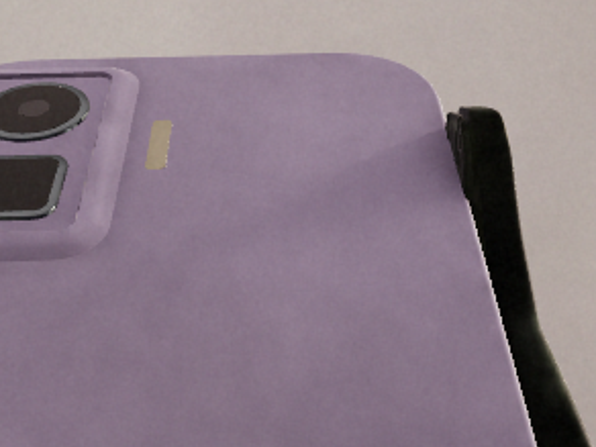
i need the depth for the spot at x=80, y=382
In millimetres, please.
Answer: 101 mm.
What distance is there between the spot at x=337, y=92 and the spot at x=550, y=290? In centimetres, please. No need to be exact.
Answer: 49 cm.
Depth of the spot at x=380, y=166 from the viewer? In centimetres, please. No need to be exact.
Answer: 13 cm.
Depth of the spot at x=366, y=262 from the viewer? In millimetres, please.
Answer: 114 mm.
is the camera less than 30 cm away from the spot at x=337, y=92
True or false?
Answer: True.
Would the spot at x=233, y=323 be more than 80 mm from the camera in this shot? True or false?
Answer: True.
